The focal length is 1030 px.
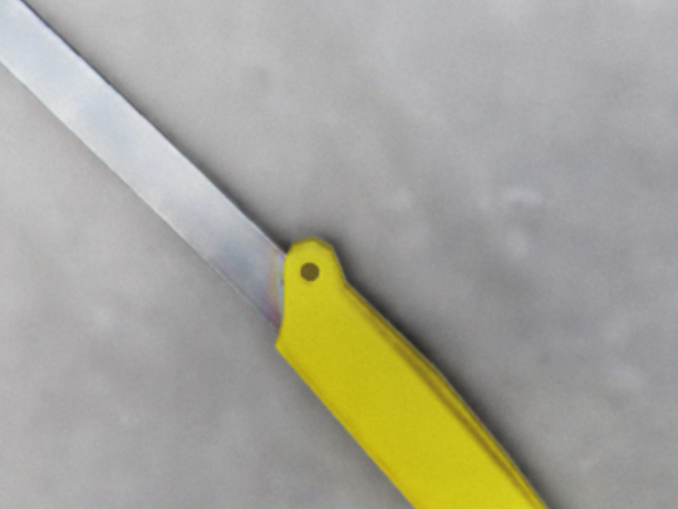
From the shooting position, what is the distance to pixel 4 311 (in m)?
0.298

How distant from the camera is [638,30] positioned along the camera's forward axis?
0.896 ft

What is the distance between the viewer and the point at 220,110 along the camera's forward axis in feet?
0.922

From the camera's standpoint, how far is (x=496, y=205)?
287 mm

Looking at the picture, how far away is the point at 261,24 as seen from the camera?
0.275 metres

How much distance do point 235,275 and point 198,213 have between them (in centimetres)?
2.0

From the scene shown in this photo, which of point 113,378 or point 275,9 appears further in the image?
point 113,378

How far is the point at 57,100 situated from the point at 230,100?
4.5 centimetres

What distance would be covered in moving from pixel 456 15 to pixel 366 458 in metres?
0.131

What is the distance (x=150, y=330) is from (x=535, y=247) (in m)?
0.112

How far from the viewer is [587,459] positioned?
12.13 inches

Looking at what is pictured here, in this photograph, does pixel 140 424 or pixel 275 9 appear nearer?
pixel 275 9

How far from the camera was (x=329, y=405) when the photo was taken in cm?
29.6

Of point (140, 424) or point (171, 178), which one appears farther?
point (140, 424)

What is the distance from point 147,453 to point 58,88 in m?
0.108

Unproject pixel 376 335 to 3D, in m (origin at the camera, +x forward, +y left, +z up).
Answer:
(0.289, -0.011, -0.022)

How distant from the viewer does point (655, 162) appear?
0.283 meters

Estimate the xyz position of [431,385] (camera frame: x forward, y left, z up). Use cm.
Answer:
(29.2, -2.6, -3.6)

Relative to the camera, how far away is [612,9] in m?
0.272

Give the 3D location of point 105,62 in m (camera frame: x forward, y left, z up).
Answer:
(0.278, 0.062, 0.052)

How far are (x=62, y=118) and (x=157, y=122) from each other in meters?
0.024
